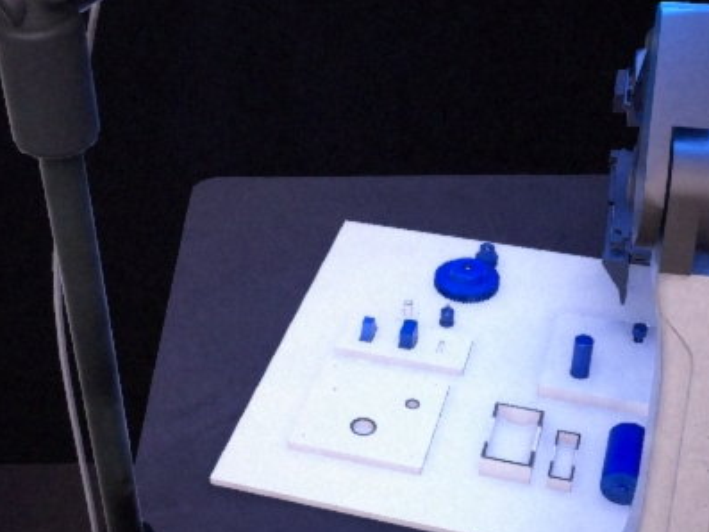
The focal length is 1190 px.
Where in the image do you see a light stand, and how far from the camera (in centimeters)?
[54, 45], 47.6 centimeters

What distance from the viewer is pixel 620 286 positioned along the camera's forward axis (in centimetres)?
99.9

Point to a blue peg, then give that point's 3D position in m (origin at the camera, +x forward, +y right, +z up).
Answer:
[583, 370], at (1.002, 0.191, -0.088)

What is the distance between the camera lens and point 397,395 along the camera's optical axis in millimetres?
998

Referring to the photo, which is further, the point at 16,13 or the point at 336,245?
the point at 336,245

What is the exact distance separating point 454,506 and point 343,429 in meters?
0.114

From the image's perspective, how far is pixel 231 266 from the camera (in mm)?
1177

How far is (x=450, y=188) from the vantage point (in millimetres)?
1297

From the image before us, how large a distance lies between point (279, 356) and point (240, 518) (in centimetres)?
18.8

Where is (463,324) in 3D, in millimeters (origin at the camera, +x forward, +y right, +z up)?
(1091, 100, -53)

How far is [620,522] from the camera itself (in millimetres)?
895

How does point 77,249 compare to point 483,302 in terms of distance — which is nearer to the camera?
point 77,249

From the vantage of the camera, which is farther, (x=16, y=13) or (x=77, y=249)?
(x=77, y=249)

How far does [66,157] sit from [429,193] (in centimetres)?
80.0

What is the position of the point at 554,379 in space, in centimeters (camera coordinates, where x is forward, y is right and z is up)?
(100.7, 16.9, -9.6)

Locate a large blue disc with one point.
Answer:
[458,286]

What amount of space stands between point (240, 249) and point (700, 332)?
0.680 meters

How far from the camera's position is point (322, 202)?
1.274 metres

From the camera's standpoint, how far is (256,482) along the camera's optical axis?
3.042ft

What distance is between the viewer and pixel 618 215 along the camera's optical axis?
3.136 feet
